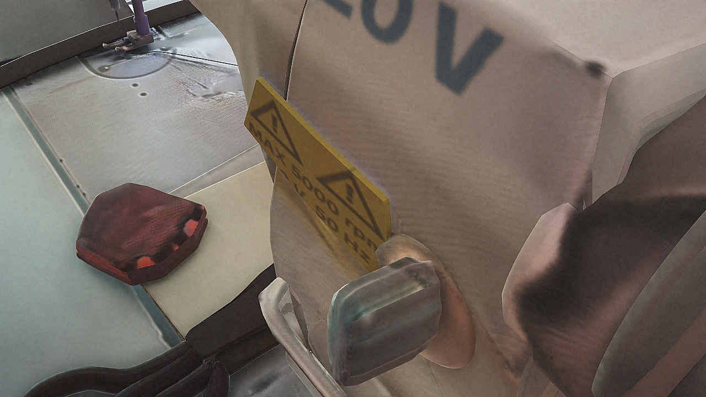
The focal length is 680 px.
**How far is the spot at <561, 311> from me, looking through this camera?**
14 cm

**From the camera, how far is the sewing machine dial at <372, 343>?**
15 cm

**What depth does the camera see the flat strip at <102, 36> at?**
50 cm

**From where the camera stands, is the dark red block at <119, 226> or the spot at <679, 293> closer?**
the spot at <679, 293>

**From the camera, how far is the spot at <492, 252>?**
15 cm

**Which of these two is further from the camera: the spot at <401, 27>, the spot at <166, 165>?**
the spot at <166, 165>

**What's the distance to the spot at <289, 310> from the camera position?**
23 cm

